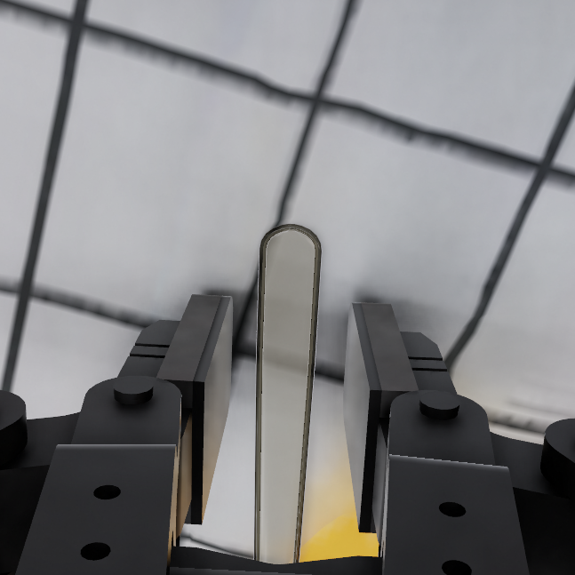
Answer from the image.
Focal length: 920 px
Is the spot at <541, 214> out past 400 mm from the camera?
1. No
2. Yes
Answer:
1. No
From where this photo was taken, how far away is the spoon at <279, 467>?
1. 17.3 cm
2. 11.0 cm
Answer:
1. 17.3 cm
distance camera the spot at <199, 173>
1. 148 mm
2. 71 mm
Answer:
1. 148 mm
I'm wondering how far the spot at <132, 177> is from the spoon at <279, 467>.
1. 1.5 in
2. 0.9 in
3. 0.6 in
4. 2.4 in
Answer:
4. 2.4 in
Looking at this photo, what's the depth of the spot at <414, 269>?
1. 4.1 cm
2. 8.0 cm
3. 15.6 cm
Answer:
3. 15.6 cm
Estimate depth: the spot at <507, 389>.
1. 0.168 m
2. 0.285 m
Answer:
1. 0.168 m
